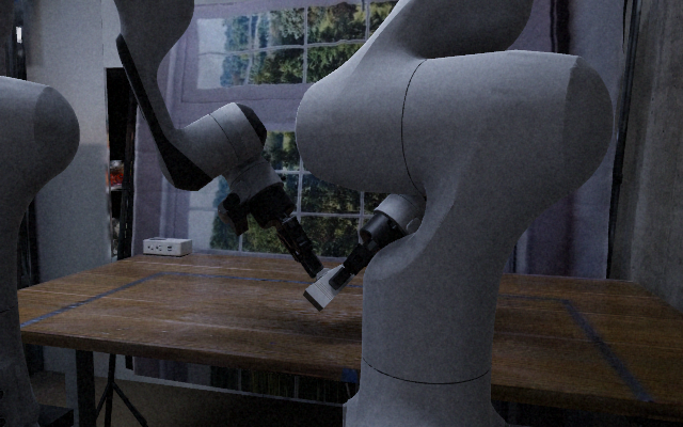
Q: Nearer to camera: the white box located at [184, 250], or pixel [457, 52]?
[A] pixel [457, 52]
[B] the white box located at [184, 250]
A: A
Q: Nearer to camera: pixel [461, 332], or pixel [344, 192]?
[A] pixel [461, 332]
[B] pixel [344, 192]
A: A
Q: Nearer to camera: pixel [427, 253], or pixel [49, 298]?
[A] pixel [427, 253]
[B] pixel [49, 298]
A: A
